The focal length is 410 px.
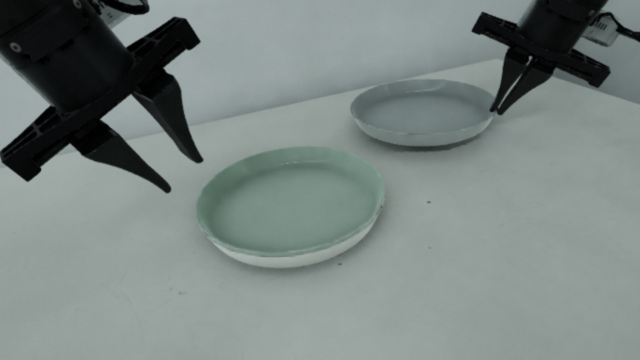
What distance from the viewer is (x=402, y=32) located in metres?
0.69

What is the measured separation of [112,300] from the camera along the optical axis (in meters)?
0.34

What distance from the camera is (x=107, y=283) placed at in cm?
35.5

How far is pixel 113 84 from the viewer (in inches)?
9.68

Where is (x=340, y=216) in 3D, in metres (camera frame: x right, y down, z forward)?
(0.019, 0.035, 0.395)

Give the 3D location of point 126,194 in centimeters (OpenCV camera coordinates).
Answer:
(-22.8, 1.6, 48.2)

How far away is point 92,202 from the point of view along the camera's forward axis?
47.2cm

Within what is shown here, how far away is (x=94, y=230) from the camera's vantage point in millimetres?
424

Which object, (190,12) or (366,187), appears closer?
(366,187)

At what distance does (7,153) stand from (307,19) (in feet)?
1.57

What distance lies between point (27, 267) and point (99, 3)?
0.831 feet

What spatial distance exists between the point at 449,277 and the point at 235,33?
45.7cm

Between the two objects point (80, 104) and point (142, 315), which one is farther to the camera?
point (142, 315)

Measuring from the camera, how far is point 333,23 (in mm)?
646

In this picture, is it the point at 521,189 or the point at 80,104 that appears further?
the point at 521,189

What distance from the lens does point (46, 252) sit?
0.40m

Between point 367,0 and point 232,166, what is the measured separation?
369 millimetres
